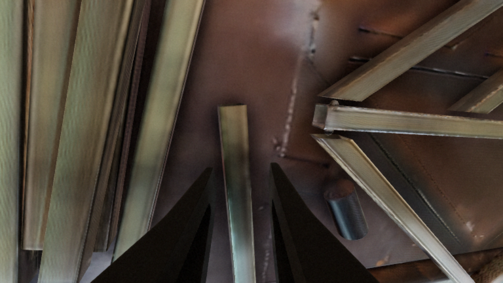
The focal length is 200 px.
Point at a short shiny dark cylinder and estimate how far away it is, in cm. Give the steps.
Location: (353, 219)
Endpoints: (334, 179), (357, 239)
Span in pixels = sqrt((357 - 334)**2 + (239 - 179)**2) = 64 px
Physical span ~ 3.8 cm
Depth = focal length * physical span / span in pixels = 200 * 3.8 / 64 = 11.9 cm
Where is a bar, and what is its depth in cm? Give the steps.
Location: (235, 169)
Endpoints: (225, 194), (251, 192)
Span in pixels = sqrt((251 - 225)**2 + (194 - 192)**2) = 26 px
Physical span ~ 1.2 cm
Depth = focal length * physical span / span in pixels = 200 * 1.2 / 26 = 9.2 cm
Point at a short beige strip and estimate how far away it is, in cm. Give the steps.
Location: (489, 88)
Endpoints: (474, 88), (491, 110)
Span in pixels = sqrt((491 - 474)**2 + (110 - 88)**2) = 28 px
Physical span ~ 1.7 cm
Depth = focal length * physical span / span in pixels = 200 * 1.7 / 28 = 12.1 cm
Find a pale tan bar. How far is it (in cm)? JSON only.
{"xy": [102, 19], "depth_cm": 5.6}
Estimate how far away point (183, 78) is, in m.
0.076
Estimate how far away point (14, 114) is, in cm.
6.6
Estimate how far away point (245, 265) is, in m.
0.107
